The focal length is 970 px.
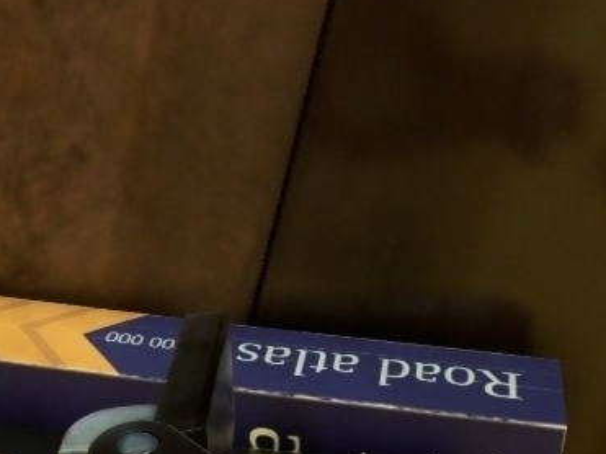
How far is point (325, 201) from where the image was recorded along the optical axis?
237mm

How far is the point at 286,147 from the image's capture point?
9.17 inches

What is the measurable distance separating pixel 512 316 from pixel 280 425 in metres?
0.068

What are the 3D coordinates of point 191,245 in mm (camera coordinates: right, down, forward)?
(-28, 5, 243)

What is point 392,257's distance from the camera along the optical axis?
0.793 ft

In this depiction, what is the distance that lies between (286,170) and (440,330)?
0.058 meters

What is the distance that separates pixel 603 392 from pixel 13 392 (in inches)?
5.94

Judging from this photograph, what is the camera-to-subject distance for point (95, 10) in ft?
0.754

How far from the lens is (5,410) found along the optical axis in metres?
0.230

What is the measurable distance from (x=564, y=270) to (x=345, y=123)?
0.067 m

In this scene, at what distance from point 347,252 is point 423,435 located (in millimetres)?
50

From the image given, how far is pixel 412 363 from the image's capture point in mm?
231

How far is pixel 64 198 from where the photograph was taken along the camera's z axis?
244mm

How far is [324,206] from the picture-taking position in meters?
0.237

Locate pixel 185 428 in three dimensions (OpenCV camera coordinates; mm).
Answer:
(-15, 25, 120)

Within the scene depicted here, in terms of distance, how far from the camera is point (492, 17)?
22.3 cm

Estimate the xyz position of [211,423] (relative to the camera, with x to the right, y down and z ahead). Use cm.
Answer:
(-1.2, 2.6, 12.6)

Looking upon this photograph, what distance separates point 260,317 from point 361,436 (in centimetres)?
4.4
